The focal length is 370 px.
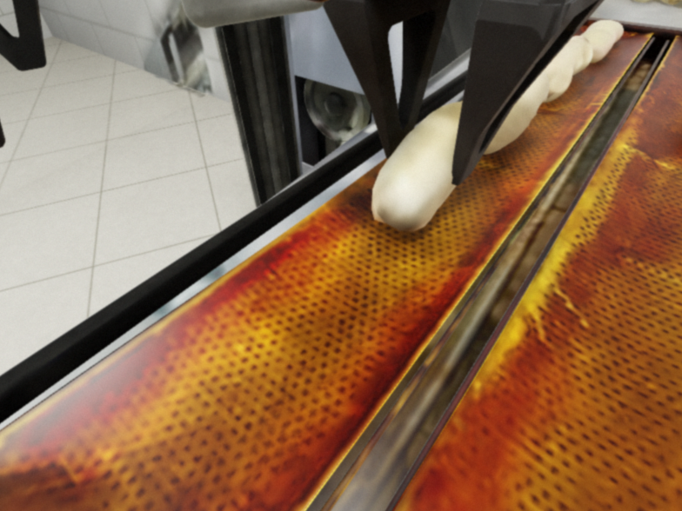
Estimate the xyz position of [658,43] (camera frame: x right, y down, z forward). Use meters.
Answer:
(0.351, -0.237, 0.451)

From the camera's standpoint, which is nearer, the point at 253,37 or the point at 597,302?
the point at 597,302

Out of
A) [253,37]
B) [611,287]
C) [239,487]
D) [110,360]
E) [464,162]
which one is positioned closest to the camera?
[239,487]

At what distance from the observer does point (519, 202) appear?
0.694ft

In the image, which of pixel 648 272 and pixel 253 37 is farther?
pixel 253 37

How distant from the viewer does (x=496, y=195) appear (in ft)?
0.73

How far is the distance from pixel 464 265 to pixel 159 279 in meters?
0.14

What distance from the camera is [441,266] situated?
18.0cm

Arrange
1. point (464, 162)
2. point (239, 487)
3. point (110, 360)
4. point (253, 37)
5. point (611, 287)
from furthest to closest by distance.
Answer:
1. point (253, 37)
2. point (611, 287)
3. point (464, 162)
4. point (110, 360)
5. point (239, 487)

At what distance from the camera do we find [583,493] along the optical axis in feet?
0.39

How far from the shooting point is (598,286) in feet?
0.59

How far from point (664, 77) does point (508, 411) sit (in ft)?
1.24

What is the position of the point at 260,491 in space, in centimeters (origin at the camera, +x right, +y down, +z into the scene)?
(-2.4, 7.0, 10.7)

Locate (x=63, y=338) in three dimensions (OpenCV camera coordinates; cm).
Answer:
(-11.2, 3.3, 14.0)

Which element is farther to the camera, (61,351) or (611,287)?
(611,287)

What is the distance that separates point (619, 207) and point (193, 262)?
23.5 cm

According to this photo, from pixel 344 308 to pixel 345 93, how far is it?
3.197 ft

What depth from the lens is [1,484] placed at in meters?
0.10

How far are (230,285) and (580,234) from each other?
0.18 m

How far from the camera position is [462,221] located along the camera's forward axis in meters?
0.21

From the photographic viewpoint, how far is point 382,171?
0.17 meters

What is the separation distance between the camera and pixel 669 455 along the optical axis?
0.421 feet
